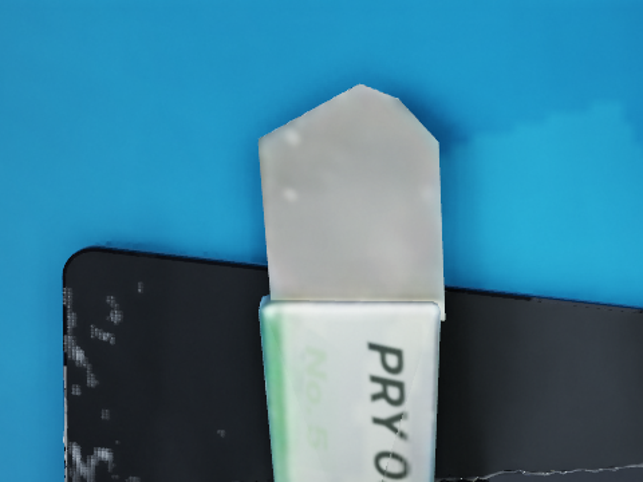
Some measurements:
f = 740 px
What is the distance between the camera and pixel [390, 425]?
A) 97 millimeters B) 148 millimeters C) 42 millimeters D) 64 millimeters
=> A)
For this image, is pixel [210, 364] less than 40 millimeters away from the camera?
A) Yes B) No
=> B)
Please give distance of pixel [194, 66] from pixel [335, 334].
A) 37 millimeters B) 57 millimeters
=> A)
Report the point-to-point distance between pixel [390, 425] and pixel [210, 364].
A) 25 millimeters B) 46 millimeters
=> A)
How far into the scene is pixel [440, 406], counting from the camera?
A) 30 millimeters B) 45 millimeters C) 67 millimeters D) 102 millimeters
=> D)
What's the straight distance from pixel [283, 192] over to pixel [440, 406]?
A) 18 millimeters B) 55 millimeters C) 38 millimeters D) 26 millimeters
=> C)
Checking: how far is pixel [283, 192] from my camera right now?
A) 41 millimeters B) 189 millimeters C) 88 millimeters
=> C)
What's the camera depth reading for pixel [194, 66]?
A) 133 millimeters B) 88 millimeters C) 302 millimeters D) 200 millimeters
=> B)
